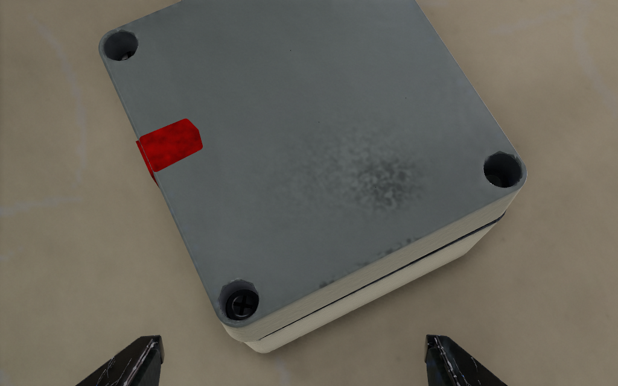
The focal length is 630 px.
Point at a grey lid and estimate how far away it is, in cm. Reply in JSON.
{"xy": [276, 154], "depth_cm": 13.9}
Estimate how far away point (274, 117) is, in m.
0.142
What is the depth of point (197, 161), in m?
0.139
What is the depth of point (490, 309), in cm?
18.8
